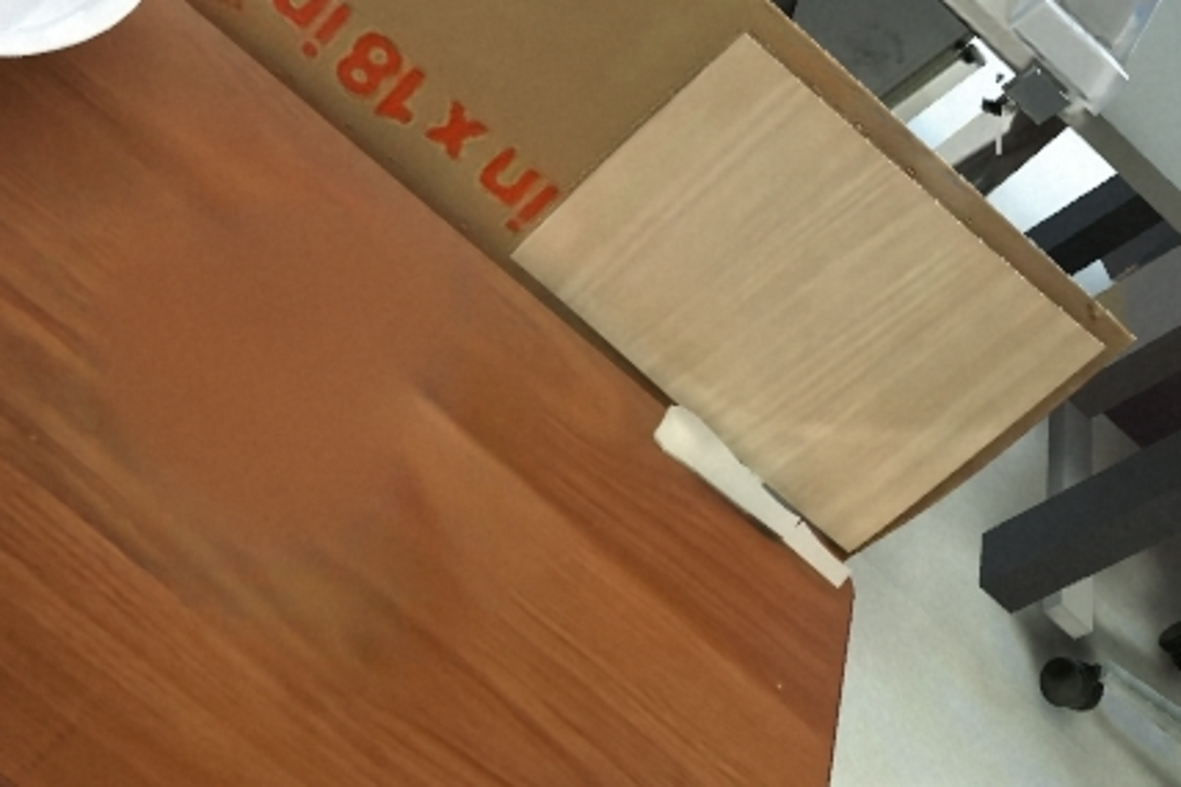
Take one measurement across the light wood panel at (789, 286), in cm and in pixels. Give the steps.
Physical size ≈ 21.4 cm
Opposite edges: (625, 141), (977, 452)
Size in pixels = sqrt((977 - 625)^2 + (452 - 141)^2) = 470 px
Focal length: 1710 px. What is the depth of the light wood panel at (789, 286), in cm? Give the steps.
Depth = focal length * physical size / size in pixels = 1710 * 21.4 / 470 = 77.9 cm
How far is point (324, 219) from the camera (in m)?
0.714
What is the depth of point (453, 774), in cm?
59.3
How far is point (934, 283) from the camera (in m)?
0.743
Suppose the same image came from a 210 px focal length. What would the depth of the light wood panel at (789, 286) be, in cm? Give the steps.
Depth = focal length * physical size / size in pixels = 210 * 21.4 / 470 = 9.6 cm
